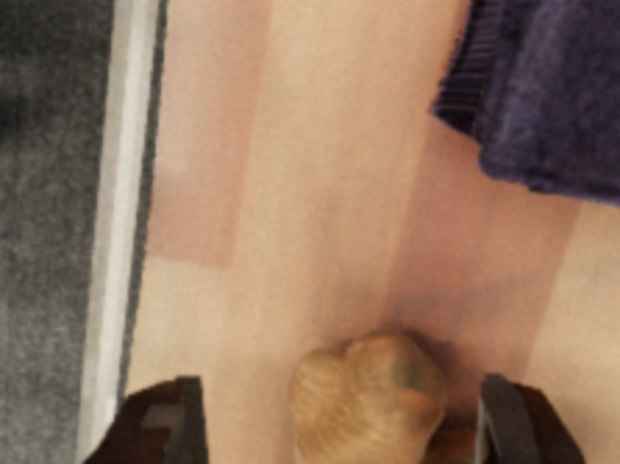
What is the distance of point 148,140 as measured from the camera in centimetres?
72.7

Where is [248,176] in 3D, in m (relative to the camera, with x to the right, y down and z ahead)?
(-0.011, -0.010, 0.162)

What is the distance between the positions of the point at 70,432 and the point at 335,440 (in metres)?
0.754

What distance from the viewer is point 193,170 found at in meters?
0.162

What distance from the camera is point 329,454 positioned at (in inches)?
6.30

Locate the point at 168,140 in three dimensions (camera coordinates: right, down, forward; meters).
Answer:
(-0.024, -0.016, 0.160)

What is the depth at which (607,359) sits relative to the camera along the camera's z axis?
6.96 inches

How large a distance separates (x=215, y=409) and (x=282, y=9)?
8.2cm

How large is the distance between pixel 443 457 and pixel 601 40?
0.087m

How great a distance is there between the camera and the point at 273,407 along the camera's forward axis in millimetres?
185

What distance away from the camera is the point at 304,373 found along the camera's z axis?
0.528 ft

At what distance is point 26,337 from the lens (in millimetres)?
818

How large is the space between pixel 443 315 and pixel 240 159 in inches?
1.92

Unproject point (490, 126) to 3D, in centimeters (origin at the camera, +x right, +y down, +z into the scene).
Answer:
(2.8, -1.7, 14.2)

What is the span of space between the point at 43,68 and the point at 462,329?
0.594m

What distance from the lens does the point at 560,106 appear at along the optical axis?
138 mm

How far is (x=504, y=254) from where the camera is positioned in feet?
0.548

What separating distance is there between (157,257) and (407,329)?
0.049m
